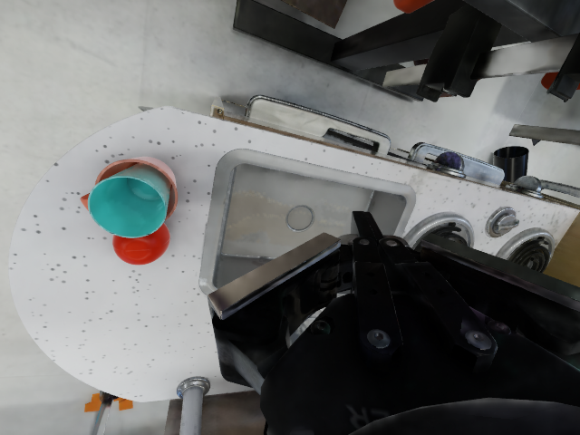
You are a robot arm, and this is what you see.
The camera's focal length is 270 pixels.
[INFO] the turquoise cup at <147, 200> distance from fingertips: 0.20m
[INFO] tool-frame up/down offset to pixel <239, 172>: down: 0.02m
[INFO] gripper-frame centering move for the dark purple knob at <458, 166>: right: 0.19m, down: 0.03m
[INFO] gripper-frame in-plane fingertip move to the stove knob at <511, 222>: right: 0.27m, down: 0.11m
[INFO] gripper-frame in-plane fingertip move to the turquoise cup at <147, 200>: left: 0.18m, down: 0.02m
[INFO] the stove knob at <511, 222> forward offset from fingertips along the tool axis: 0.22m
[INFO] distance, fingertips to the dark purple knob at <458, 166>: 0.31m
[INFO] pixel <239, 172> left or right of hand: left
